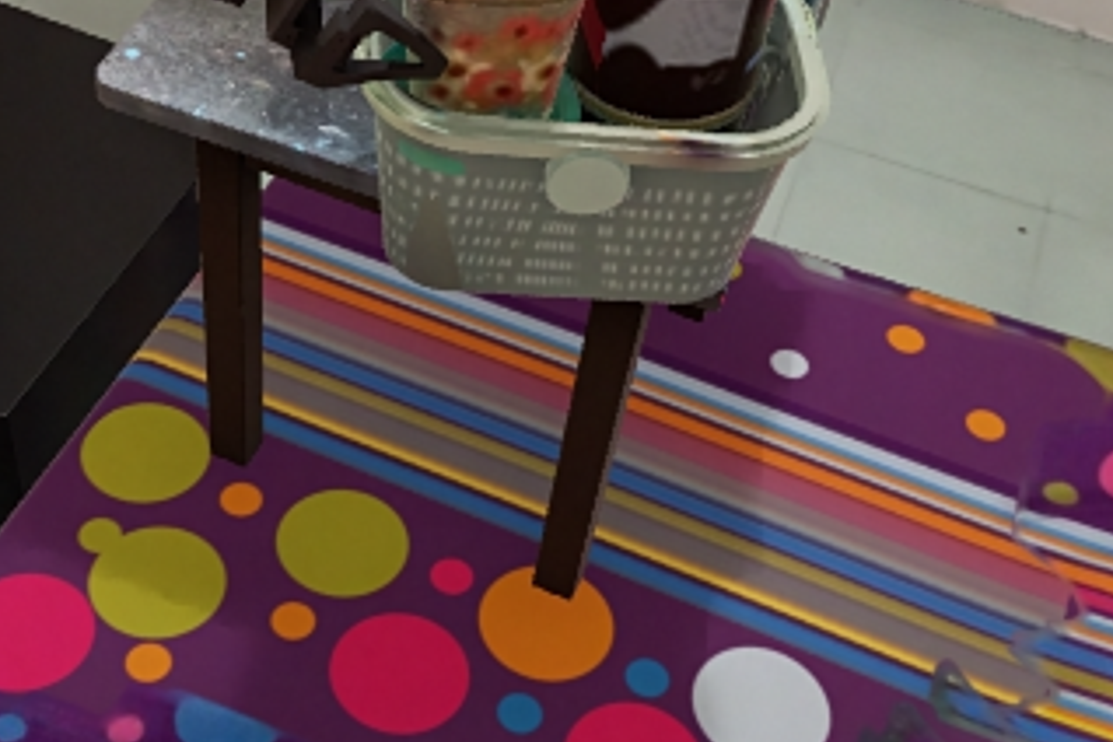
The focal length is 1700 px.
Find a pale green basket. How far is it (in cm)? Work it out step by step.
Location: (659, 229)
Edge pixels: (382, 228), (825, 118)
Size in pixels = √((825 − 382)² + (228 − 118)²) = 456 px
Physical size ≈ 29.3 cm
Distance = focal length × physical size ÷ size in pixels = 1700 × 29.3 ÷ 456 = 109.2 cm
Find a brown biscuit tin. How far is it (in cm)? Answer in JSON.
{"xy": [691, 47], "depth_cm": 104.2}
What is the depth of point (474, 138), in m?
1.016
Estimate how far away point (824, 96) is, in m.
1.076
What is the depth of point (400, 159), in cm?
107.2
